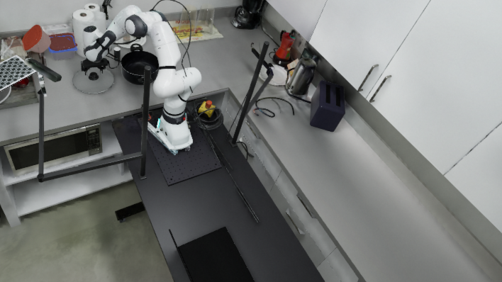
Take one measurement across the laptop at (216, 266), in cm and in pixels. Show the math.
Real span ~ 24.3 cm
Edge pixels: (190, 280), (240, 255)
Apparent span = sqrt((240 - 190)**2 + (280 - 255)**2) = 56 px
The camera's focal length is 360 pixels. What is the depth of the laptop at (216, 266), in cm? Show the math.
Depth = focal length * real span / apparent span = 360 * 24.3 / 56 = 156.2 cm
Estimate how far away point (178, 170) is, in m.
1.826
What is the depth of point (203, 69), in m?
2.511
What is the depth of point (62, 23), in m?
2.406
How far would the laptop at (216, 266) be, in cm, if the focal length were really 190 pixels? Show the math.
Depth = focal length * real span / apparent span = 190 * 24.3 / 56 = 82.4 cm
